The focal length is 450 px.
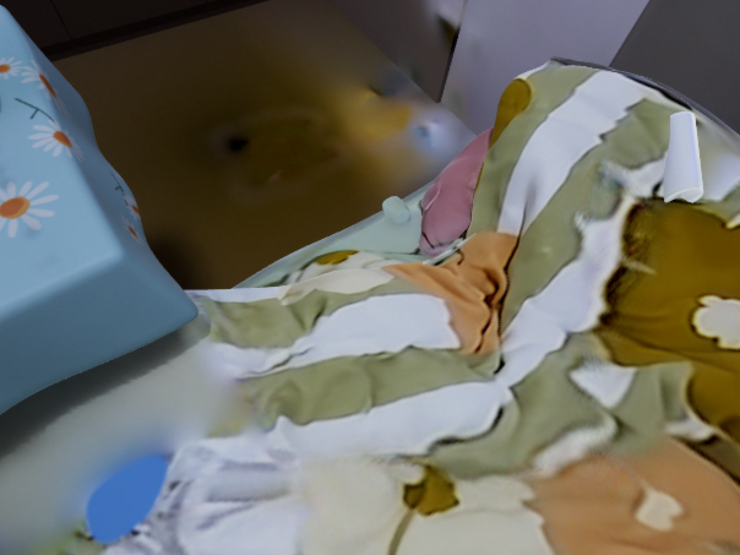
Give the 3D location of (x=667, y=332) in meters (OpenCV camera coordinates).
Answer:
(0.352, 0.065, 0.524)

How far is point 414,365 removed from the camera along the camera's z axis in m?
0.49

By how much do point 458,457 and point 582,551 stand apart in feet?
0.48

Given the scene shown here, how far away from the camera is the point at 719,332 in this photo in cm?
50.8

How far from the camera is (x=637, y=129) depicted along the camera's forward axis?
595mm

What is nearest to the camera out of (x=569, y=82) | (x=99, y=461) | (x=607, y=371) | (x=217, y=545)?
(x=217, y=545)

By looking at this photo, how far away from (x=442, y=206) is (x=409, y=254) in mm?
83

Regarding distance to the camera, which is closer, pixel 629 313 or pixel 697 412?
pixel 697 412

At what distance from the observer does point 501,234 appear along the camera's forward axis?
0.58 m

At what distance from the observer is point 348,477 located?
46.5cm

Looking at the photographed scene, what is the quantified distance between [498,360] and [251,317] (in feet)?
0.95

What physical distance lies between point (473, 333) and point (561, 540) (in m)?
0.23

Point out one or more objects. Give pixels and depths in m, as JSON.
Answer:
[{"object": "white cylinder", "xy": [685, 170], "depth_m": 0.565}]

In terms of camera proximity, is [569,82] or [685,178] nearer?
[685,178]

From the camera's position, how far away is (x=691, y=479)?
19.47 inches

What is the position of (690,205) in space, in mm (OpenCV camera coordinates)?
(413, -93, 571)

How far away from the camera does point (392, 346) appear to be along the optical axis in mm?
506

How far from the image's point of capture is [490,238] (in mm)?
585
